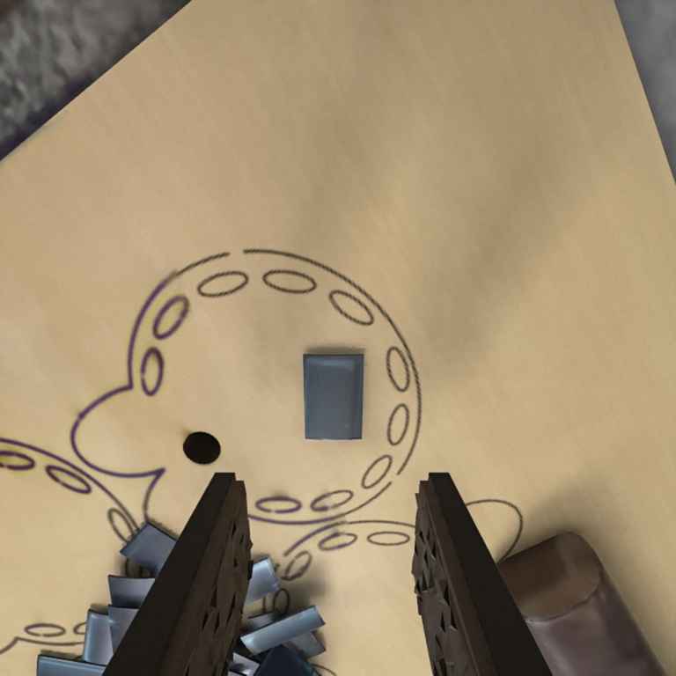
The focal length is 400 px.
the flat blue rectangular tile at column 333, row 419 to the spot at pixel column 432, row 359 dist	3 cm.
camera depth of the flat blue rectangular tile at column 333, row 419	11 cm.
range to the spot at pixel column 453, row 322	10 cm.
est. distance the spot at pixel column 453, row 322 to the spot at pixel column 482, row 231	2 cm.
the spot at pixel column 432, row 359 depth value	10 cm.
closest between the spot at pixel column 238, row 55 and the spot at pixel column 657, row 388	The spot at pixel column 238, row 55.
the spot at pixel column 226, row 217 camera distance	9 cm.
